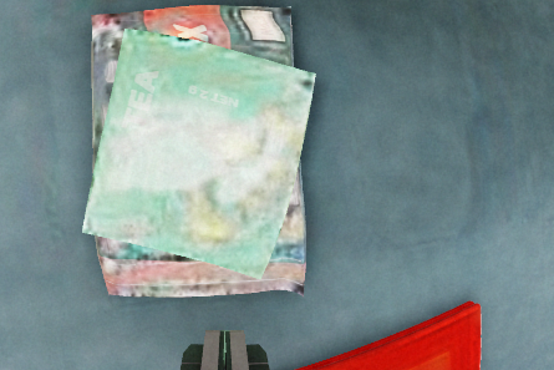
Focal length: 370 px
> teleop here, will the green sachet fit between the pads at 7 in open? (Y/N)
Y.
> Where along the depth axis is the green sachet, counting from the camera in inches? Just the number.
6.2
